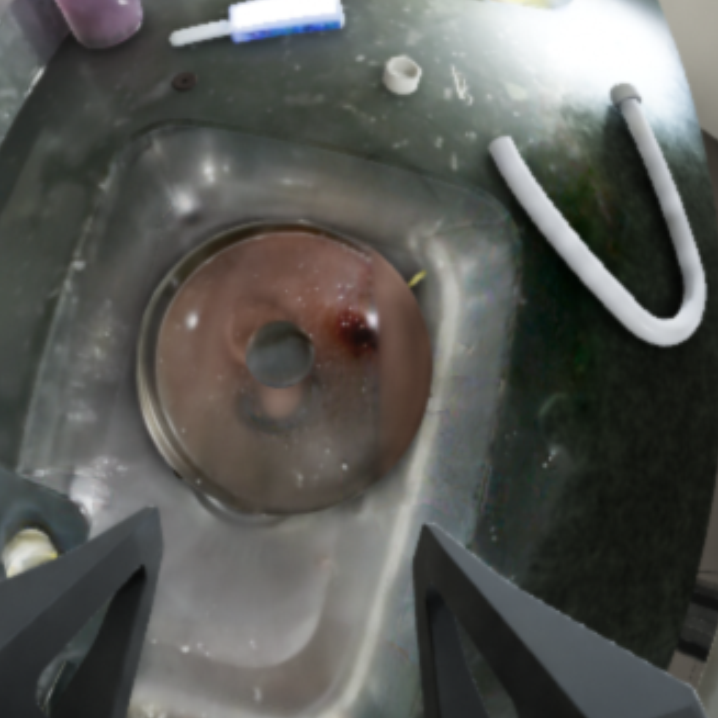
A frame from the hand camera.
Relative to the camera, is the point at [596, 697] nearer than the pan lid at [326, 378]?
Yes

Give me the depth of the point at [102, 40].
27.3 centimetres

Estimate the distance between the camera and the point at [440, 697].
8.2 centimetres

